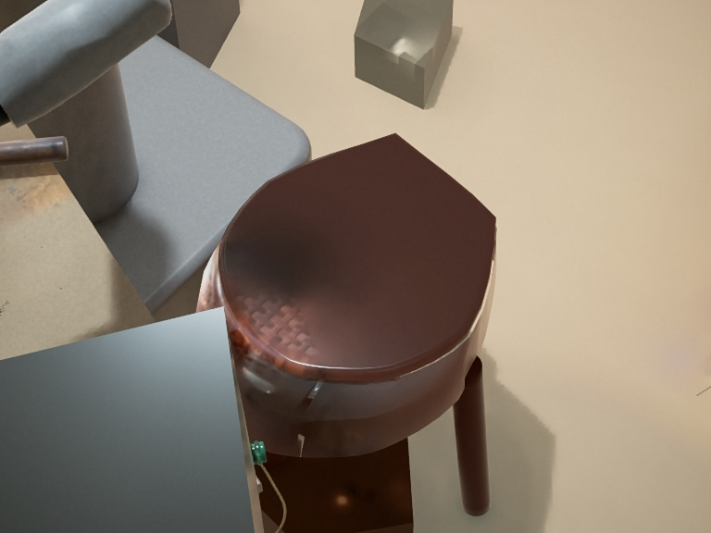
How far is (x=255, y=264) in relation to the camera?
7.664ft

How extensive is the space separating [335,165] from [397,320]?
268mm

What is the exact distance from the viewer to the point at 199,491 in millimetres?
1421

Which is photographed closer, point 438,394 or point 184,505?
point 184,505

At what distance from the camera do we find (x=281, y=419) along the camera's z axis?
2.255m

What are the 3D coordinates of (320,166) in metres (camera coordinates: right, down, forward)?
(-0.048, -0.138, 2.427)

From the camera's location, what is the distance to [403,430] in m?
2.290

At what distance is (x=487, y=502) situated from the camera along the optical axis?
102.26 inches

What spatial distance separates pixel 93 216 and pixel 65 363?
113.6 cm

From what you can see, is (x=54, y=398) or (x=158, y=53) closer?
(x=54, y=398)

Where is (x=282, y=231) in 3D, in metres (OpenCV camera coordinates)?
(-0.098, -0.047, 2.365)

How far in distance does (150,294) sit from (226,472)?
114.0 centimetres

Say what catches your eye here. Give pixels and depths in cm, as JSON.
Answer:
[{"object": "reddish-brown stool", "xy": [326, 310], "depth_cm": 229.3}]

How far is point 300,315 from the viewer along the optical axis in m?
2.290

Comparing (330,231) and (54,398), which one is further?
(330,231)

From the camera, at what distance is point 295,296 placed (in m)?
2.306

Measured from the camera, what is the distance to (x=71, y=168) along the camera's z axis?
2.506m

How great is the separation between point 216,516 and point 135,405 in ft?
0.410
